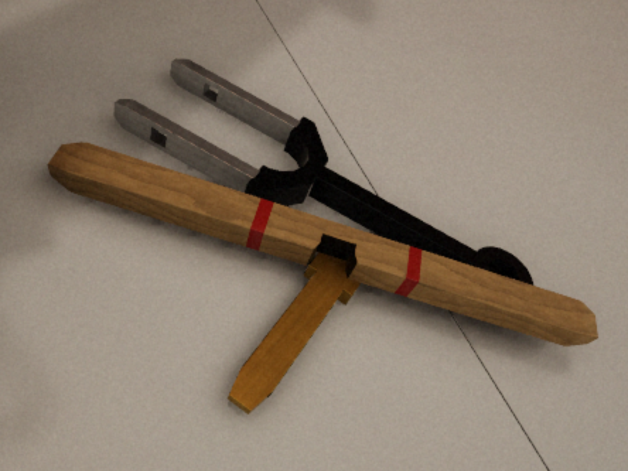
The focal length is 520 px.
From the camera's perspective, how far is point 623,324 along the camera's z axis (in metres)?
0.195

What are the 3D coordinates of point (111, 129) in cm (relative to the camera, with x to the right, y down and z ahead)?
(-6.8, -3.5, 17.3)

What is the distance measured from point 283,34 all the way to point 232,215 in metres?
0.131

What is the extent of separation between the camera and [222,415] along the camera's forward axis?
12.7cm

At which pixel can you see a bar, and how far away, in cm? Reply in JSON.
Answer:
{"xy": [149, 181], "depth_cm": 14.7}

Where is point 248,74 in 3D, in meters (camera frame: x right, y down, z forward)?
(-0.027, -0.067, 0.216)

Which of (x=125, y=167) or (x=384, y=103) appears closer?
(x=125, y=167)

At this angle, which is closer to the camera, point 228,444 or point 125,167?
point 228,444

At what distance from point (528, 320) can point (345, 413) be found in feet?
0.204

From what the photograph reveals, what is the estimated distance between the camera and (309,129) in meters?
0.189

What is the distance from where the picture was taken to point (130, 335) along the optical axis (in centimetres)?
13.2

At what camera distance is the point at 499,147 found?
24.3cm

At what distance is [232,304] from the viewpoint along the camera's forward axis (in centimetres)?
14.7

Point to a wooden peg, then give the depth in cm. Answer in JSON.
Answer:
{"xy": [323, 273], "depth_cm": 15.6}

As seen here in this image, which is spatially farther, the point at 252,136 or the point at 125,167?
the point at 252,136

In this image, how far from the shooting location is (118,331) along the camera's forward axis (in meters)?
0.132

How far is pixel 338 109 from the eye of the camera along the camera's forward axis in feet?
0.724

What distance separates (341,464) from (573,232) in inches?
5.88

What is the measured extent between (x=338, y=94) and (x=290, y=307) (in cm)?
11.8
